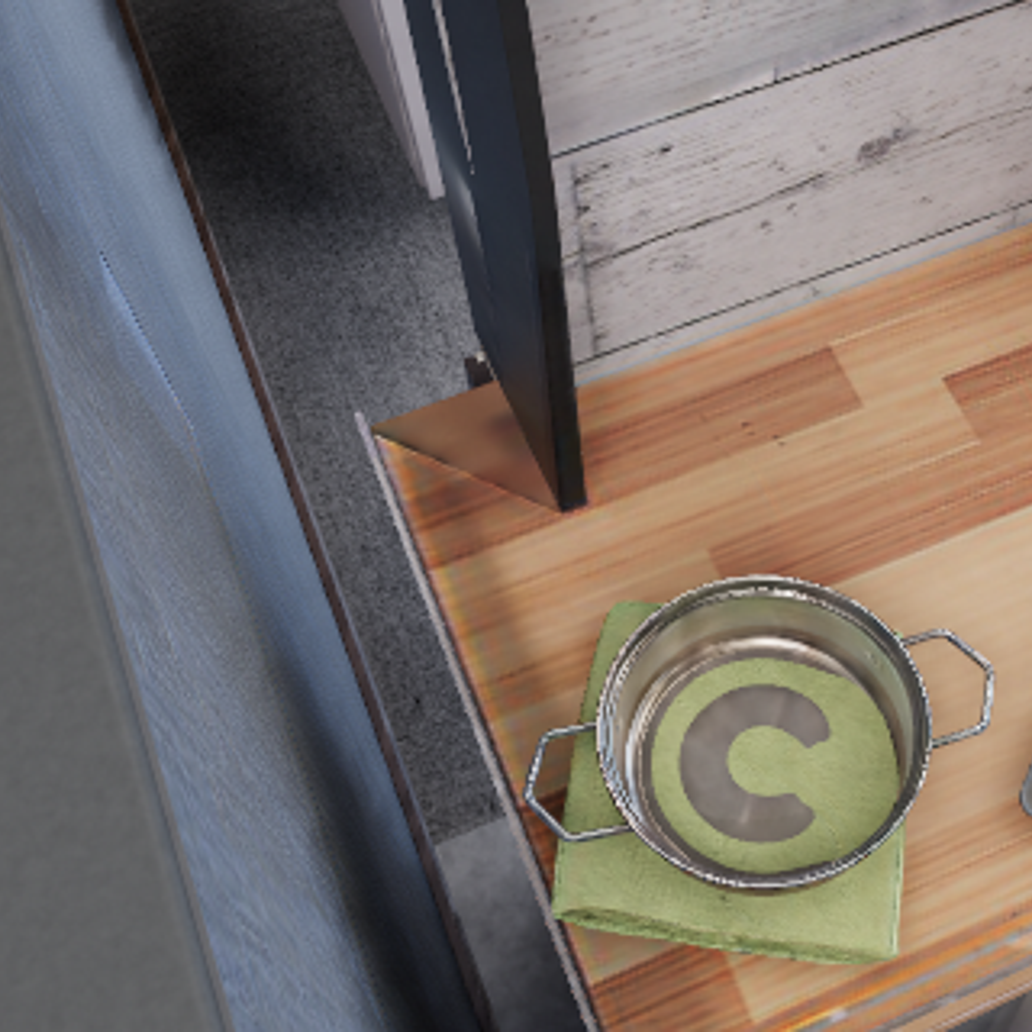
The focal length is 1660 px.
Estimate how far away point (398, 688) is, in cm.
116.2
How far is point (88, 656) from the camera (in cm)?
31.9
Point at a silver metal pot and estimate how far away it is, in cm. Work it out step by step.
Position in the image: (646, 678)
Opposite edges: (636, 628), (882, 844)
Apparent size = √((882 - 636)² + (844 - 628)²) = 327 px
Physical size ≈ 10.1 cm
Distance = focal length × physical size / apparent size = 1660 × 10.1 / 327 = 51.3 cm
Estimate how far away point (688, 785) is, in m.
0.52
